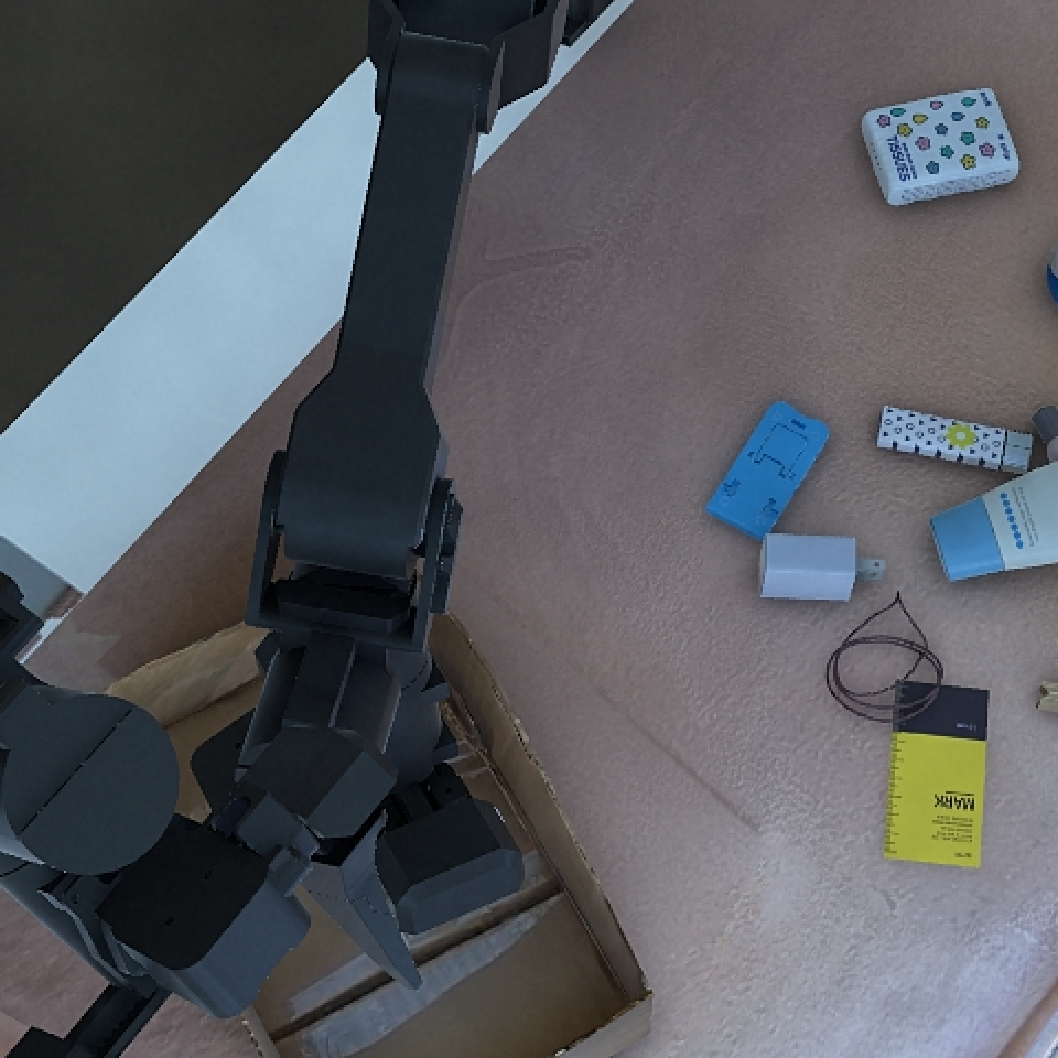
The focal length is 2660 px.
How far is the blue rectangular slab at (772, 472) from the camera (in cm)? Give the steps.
Physical span ~ 3.7 cm
Opposite edges: (740, 452), (797, 488)
Span in the image = sqrt((797 - 740)**2 + (488 - 452)**2) = 67 px
Distance from the camera = focal length * physical span / span in the image = 2660 * 3.7 / 67 = 146.9 cm
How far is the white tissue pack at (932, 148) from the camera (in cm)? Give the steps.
Physical span ~ 7.9 cm
Opposite edges: (872, 161), (1007, 132)
Span in the image = sqrt((1007 - 872)**2 + (161 - 132)**2) = 138 px
Distance from the camera = focal length * physical span / span in the image = 2660 * 7.9 / 138 = 152.3 cm
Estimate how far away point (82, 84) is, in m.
2.369
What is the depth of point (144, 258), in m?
2.302
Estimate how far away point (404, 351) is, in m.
1.119
